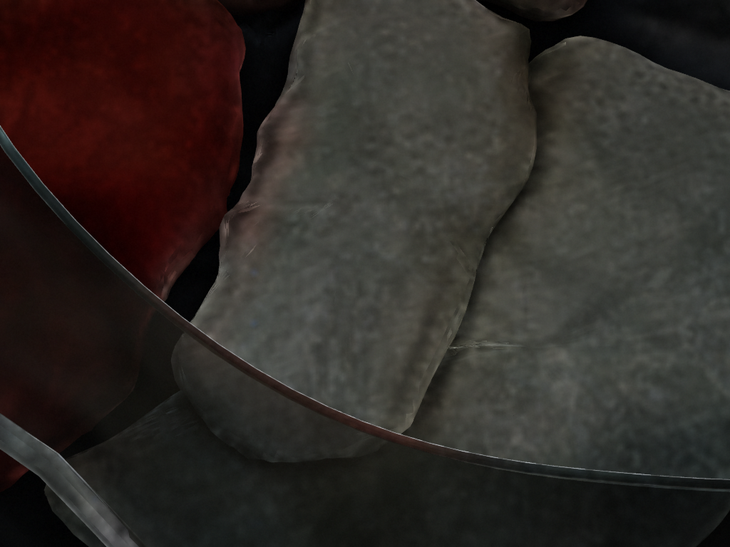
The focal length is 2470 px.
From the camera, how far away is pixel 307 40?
698mm

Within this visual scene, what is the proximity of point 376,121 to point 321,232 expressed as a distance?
0.149 feet

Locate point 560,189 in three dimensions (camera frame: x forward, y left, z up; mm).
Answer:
(687, -54, 23)

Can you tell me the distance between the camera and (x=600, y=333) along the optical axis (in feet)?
2.184

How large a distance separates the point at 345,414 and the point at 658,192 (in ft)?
0.860

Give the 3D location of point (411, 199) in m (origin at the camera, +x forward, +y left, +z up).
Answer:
(0.666, -0.013, 0.020)

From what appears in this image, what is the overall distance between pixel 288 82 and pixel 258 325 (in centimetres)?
9.5

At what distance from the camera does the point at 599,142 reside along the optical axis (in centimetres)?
69.9

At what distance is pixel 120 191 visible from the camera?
65.3cm

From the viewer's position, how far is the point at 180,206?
2.153ft

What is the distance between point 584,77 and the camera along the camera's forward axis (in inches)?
28.01

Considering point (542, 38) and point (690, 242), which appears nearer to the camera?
point (690, 242)

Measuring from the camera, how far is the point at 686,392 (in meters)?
0.674

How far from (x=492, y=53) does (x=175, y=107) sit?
0.315ft

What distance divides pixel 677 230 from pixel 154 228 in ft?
0.477

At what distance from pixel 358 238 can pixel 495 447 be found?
66mm

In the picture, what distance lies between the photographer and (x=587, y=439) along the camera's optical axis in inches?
25.99

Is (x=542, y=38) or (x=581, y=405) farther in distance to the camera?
(x=542, y=38)

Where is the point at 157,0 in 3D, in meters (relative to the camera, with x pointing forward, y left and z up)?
(0.687, 0.058, 0.076)

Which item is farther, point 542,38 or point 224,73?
point 542,38

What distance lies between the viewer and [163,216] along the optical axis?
0.654 m
